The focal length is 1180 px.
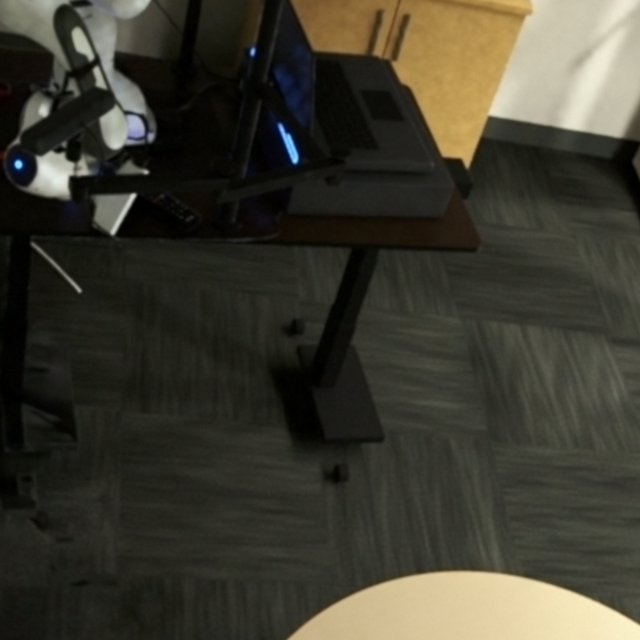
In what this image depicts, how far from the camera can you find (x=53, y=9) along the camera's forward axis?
1.903 meters

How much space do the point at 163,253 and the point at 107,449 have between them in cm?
77.2

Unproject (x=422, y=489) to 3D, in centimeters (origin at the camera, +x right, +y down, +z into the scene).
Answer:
(26.7, 44.0, 304.6)

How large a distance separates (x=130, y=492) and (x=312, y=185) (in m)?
0.919

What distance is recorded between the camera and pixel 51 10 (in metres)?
1.901

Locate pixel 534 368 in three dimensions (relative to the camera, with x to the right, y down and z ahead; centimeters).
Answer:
(64.0, 14.4, 349.6)

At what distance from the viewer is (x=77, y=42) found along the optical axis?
75.97 inches

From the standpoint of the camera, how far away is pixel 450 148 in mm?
3975

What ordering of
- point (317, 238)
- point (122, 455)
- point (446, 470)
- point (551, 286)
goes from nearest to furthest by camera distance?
point (317, 238)
point (122, 455)
point (446, 470)
point (551, 286)

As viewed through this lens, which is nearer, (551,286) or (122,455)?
(122,455)

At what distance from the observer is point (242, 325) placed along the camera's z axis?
3342 mm

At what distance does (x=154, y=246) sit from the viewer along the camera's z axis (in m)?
3.501

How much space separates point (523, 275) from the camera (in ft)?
12.525

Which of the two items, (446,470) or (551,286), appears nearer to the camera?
(446,470)

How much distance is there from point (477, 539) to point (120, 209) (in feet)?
4.412

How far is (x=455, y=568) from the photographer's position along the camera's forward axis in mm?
2880

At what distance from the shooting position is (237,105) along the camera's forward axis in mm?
2673

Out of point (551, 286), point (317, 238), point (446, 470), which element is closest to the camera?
point (317, 238)

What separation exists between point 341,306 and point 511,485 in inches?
26.85

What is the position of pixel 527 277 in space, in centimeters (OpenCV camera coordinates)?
(67.1, -13.8, 381.5)

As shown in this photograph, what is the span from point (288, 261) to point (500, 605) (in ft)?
6.040

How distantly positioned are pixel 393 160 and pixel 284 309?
41.52 inches
